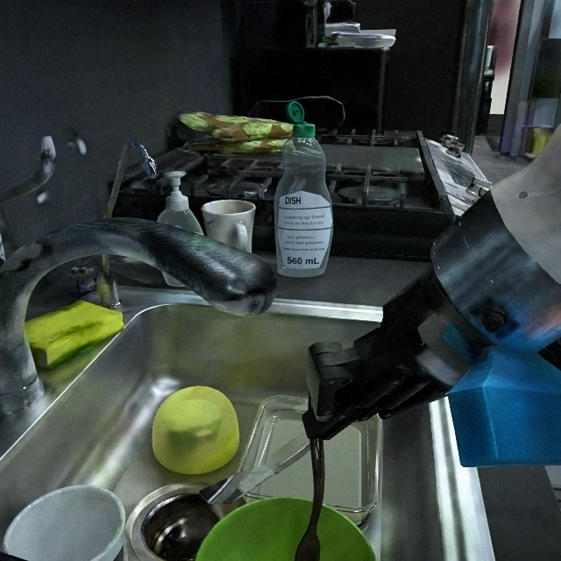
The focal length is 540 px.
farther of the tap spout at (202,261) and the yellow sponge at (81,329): yellow sponge
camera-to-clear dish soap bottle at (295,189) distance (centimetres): 76.3
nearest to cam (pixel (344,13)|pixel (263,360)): pixel (263,360)
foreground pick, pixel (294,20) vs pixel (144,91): pixel (144,91)
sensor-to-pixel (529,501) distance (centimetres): 41.9
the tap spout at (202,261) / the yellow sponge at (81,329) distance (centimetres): 31.3
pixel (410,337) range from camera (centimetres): 32.3
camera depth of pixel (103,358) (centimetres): 62.5
